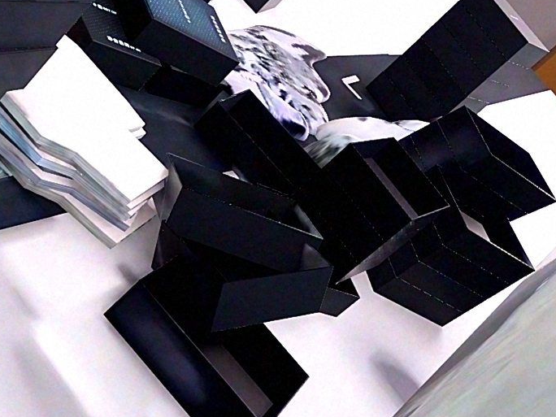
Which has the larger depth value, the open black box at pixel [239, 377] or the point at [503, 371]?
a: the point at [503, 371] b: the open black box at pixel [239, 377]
b
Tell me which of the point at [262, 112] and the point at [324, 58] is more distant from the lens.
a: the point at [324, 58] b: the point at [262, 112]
a
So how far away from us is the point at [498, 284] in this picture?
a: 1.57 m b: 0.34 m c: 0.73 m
a
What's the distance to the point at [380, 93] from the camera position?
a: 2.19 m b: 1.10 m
a
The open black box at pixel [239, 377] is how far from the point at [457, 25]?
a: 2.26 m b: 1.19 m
b
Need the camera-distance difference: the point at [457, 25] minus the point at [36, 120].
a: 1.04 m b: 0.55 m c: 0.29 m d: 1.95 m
a
